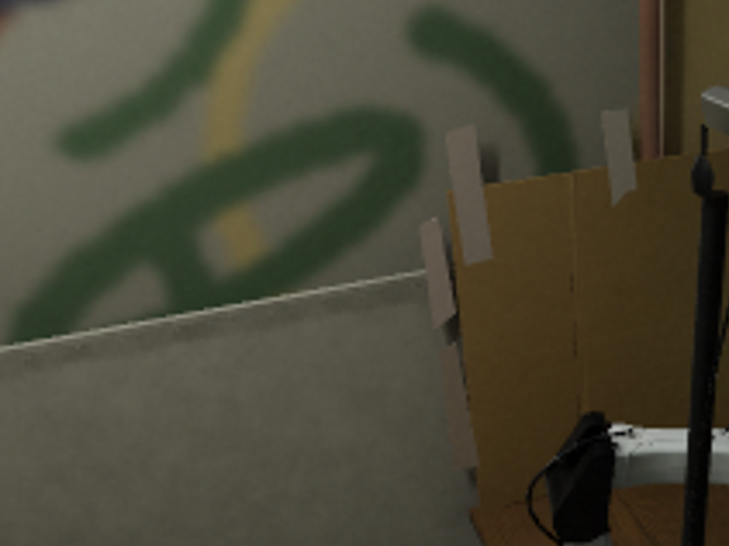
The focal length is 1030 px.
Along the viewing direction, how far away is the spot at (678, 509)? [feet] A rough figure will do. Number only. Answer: 6
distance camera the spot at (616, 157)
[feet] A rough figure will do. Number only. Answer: 5
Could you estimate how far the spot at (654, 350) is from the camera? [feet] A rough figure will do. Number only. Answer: 6
